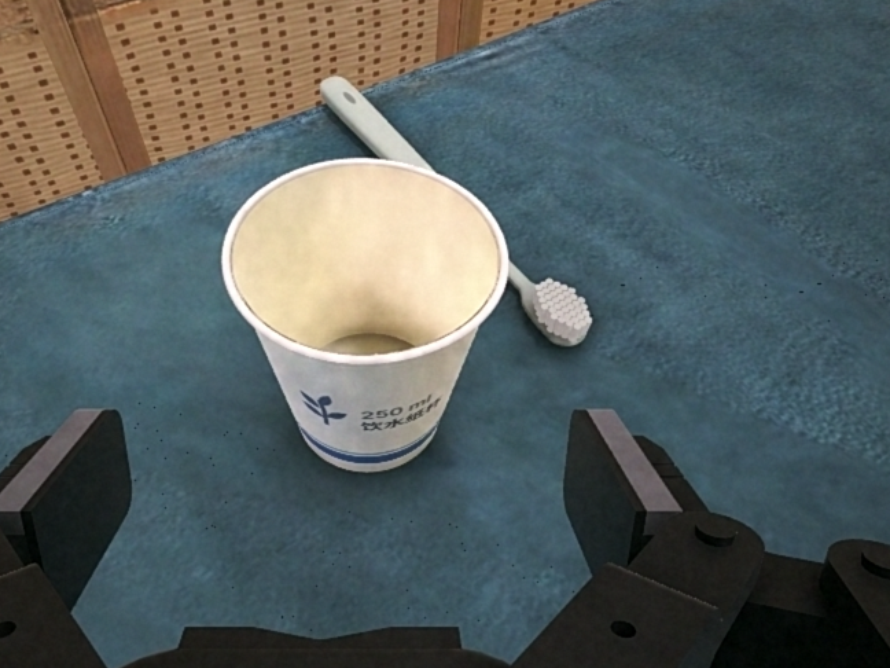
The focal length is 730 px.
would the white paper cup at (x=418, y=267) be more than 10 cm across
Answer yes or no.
no
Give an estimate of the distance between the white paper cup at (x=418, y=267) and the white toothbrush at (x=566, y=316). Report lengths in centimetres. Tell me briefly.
Around 6.6 cm.
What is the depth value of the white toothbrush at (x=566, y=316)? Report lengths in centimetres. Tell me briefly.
Roughly 27.3 cm.
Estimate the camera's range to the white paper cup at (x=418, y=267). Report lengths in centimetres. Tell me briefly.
That's 24.1 cm.
